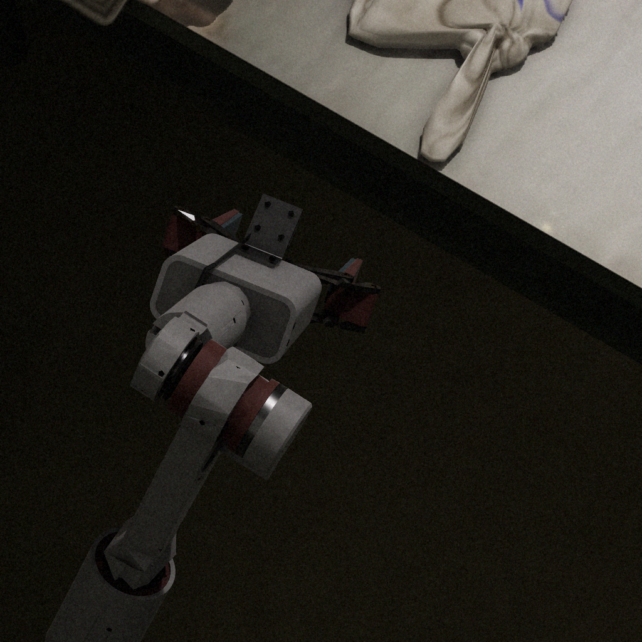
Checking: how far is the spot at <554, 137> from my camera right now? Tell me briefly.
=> Roughly 6.2 feet.
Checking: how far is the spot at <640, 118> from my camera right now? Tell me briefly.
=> Roughly 6.2 feet.
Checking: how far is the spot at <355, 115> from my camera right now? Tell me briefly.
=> Roughly 6.2 feet.
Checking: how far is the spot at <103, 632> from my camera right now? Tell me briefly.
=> Roughly 5.1 feet.
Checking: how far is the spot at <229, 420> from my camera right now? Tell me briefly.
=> Roughly 4.7 feet.
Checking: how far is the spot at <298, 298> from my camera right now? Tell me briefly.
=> Roughly 5.1 feet.
